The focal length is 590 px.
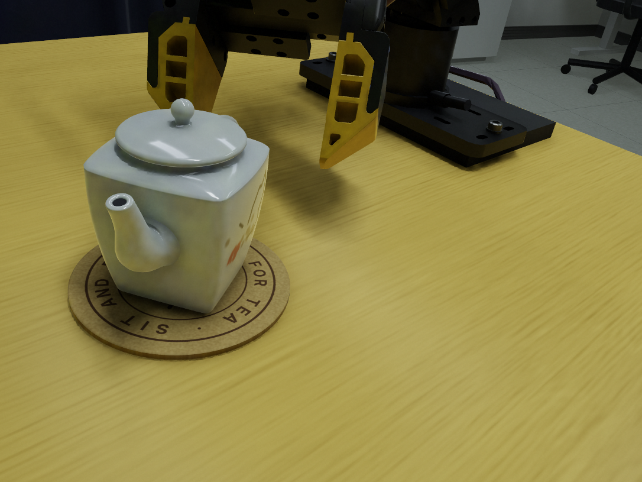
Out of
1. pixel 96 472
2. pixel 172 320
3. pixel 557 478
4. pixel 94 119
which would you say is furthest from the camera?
pixel 94 119

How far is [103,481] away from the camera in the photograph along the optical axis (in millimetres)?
190

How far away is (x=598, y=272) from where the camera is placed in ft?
1.089

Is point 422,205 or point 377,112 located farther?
point 422,205

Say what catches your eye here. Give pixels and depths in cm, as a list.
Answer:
- white teapot (195, 224): 22.2 cm
- teapot lid (182, 125): 23.2 cm

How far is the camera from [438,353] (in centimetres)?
26.0

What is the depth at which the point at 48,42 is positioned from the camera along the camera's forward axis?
0.552 meters

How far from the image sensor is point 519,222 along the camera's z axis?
36.9cm

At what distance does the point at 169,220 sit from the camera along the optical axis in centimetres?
22.3

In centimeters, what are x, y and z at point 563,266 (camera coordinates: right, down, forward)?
(13.6, 1.4, 33.3)

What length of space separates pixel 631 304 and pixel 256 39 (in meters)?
0.254

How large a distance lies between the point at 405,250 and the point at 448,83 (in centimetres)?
28.1

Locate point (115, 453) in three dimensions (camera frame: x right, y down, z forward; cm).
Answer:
(-6.9, 7.2, 19.9)

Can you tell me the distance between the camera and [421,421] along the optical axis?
0.227m

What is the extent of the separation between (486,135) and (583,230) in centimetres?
10.0

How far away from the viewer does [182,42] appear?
30.9 centimetres

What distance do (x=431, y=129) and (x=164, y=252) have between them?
268mm

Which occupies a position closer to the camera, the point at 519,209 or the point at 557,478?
the point at 557,478
